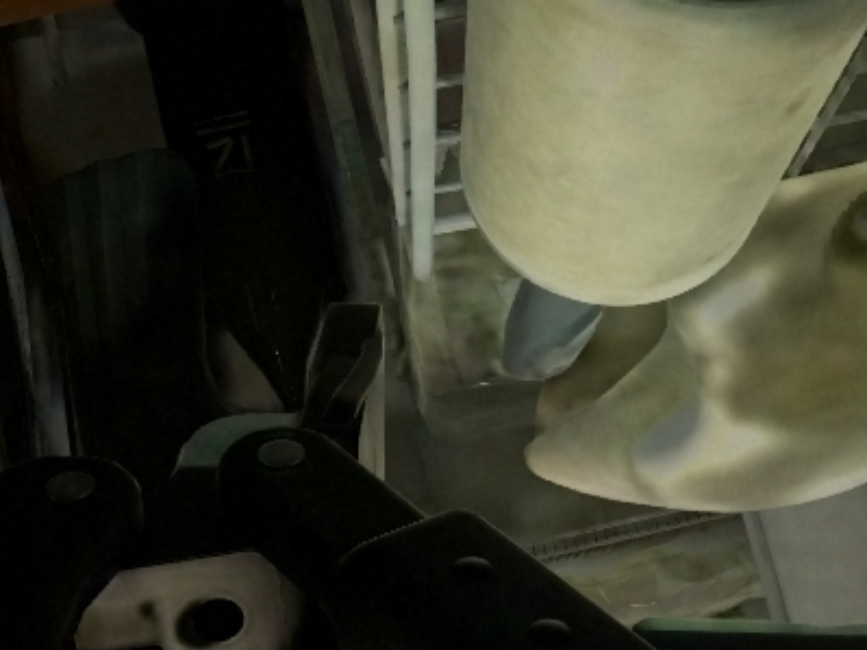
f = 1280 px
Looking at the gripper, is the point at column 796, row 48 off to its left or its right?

That's right.

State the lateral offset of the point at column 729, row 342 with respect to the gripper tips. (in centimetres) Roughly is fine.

For the point at column 729, row 342: 3 cm right.

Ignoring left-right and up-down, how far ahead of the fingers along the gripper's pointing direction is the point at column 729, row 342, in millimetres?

About 113 mm.

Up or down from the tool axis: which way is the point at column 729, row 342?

You'd move down.

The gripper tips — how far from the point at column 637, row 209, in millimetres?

43 mm in a straight line.

